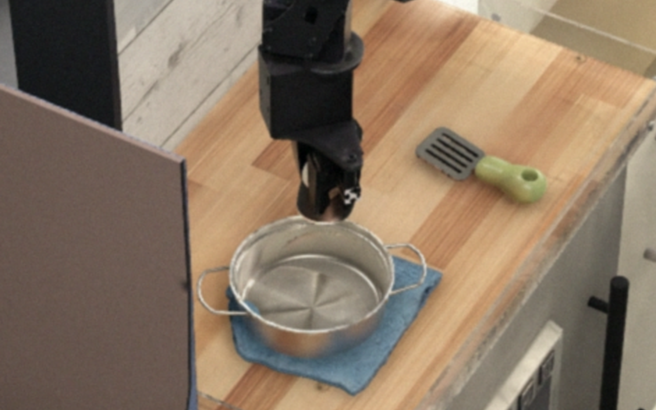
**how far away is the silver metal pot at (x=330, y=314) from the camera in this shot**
1.64 m.

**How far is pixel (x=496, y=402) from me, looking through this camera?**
1.76 m.

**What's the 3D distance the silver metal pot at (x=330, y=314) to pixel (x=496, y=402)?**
0.16 m.

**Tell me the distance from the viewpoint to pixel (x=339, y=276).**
1.66 m.

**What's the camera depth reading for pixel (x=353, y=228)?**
1.65 m.

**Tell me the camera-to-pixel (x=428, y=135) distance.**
1.75 m.

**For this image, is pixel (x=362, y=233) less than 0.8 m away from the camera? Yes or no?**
No.

